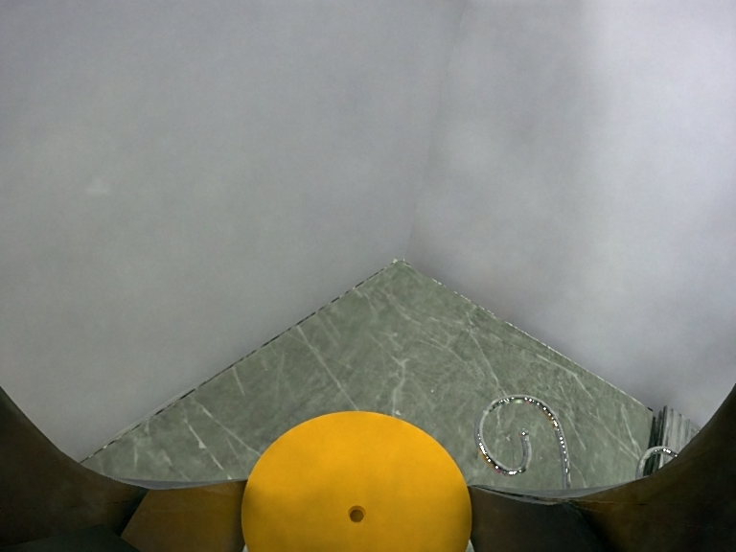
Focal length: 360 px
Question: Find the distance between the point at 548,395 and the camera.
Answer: It's about 0.584 meters away.

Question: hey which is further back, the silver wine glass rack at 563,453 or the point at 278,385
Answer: The point at 278,385, by depth.

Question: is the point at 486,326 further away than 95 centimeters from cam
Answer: No

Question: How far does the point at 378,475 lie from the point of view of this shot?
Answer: I'd estimate 0.107 meters.

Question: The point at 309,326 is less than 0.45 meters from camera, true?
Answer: No

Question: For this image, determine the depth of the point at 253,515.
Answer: Somewhere near 0.092 meters.

